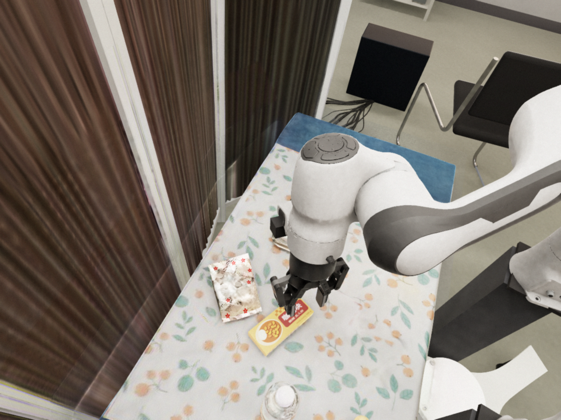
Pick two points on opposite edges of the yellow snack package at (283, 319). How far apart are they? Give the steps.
True size ≈ 15.3 cm
Endpoints: (255, 344), (304, 302)
Apparent size = √((304 - 255)² + (344 - 302)²) = 65 px
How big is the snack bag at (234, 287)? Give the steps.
True size ≈ 14.7 cm
Endpoints: (228, 259), (242, 317)
Apparent size = √((242 - 228)² + (317 - 259)²) = 60 px
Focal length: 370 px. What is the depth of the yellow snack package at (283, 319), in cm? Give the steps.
Distance = focal length × true size / apparent size = 370 × 15.3 / 65 = 87.1 cm
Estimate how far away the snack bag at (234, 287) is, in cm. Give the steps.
Distance = focal length × true size / apparent size = 370 × 14.7 / 60 = 90.7 cm
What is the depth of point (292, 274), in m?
0.590
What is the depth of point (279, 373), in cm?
81.7
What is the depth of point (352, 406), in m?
0.790
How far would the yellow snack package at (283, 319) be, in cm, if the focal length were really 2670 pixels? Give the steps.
Distance = focal length × true size / apparent size = 2670 × 15.3 / 65 = 628.5 cm
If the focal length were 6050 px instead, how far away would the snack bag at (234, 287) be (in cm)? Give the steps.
Distance = focal length × true size / apparent size = 6050 × 14.7 / 60 = 1482.2 cm
